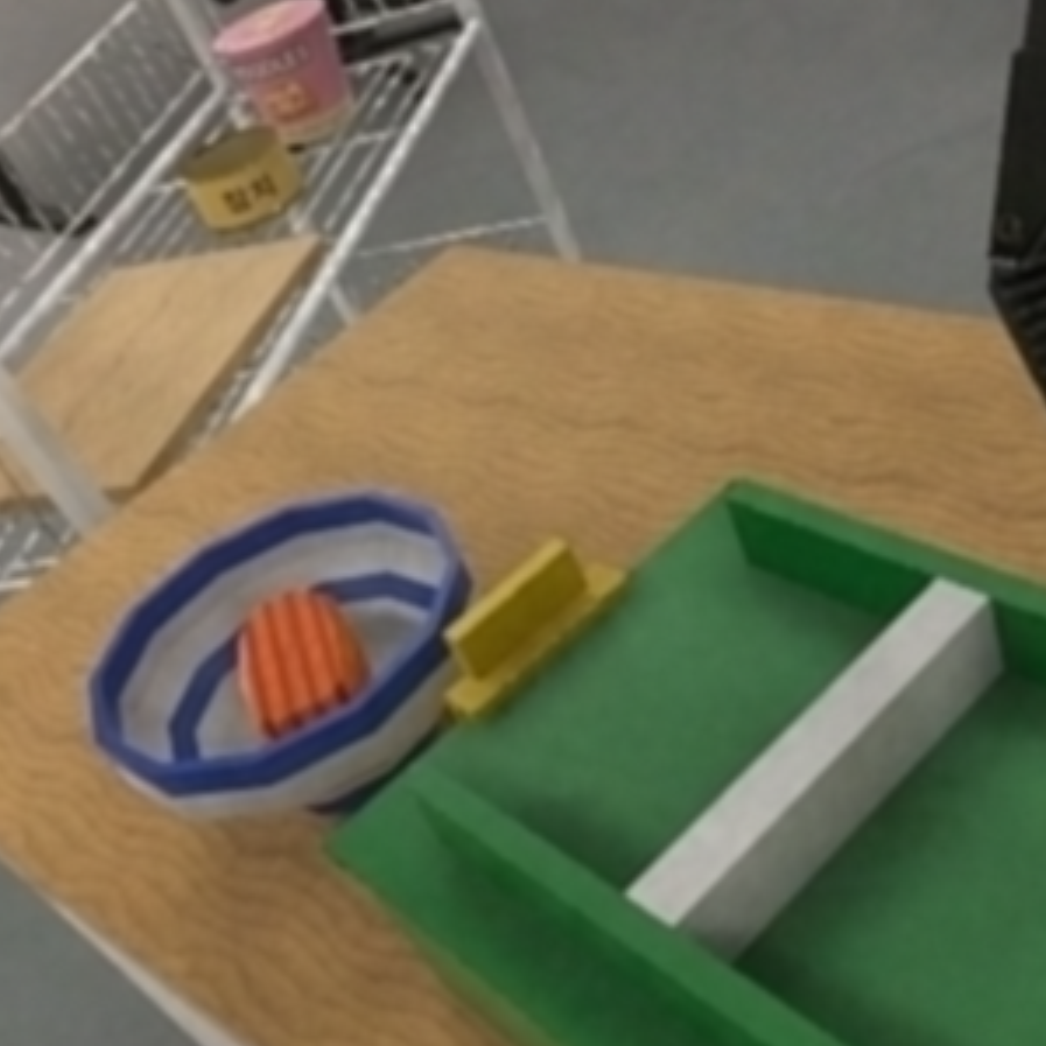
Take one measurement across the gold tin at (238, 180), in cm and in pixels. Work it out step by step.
Real size ~ 7.2 cm
Endpoints: (196, 202), (290, 155)
Size in the image = sqrt((290 - 196)**2 + (202 - 155)**2) = 105 px
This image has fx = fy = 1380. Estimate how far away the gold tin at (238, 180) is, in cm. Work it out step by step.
Depth = focal length * real size / size in the image = 1380 * 7.2 / 105 = 94.6 cm
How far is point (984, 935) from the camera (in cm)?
26.4
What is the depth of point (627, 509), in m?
0.500
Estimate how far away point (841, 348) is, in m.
0.533
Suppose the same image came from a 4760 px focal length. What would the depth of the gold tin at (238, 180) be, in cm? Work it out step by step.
Depth = focal length * real size / size in the image = 4760 * 7.2 / 105 = 326.4 cm
